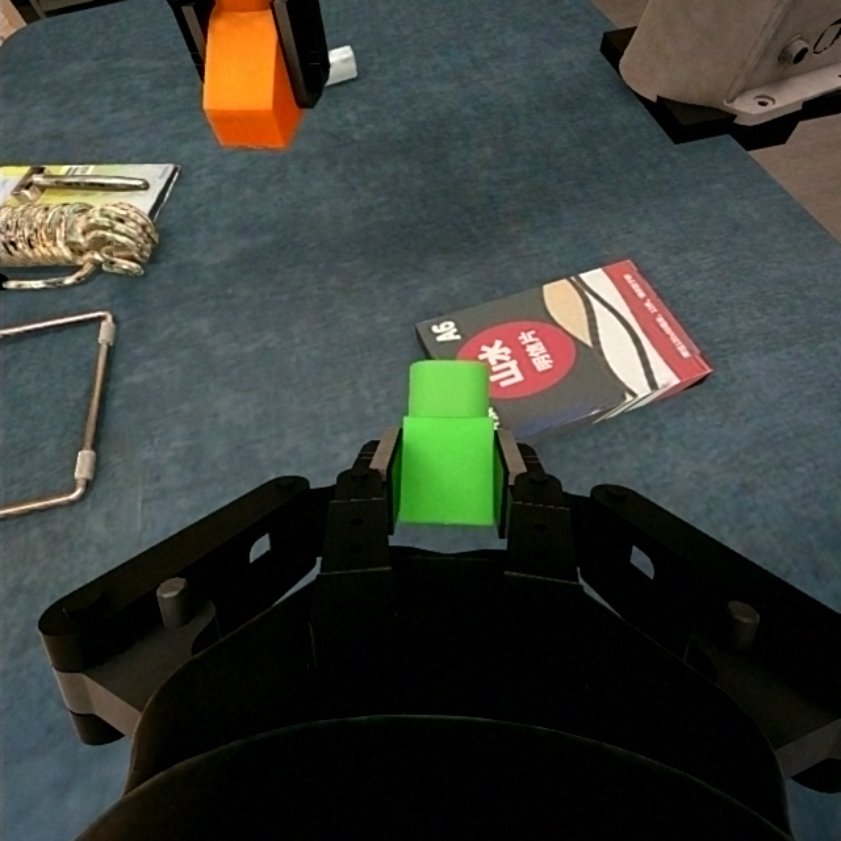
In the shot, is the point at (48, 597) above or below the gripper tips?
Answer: below
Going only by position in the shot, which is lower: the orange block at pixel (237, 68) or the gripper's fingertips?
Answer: the gripper's fingertips
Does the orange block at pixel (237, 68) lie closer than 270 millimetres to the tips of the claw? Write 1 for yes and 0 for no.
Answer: 1
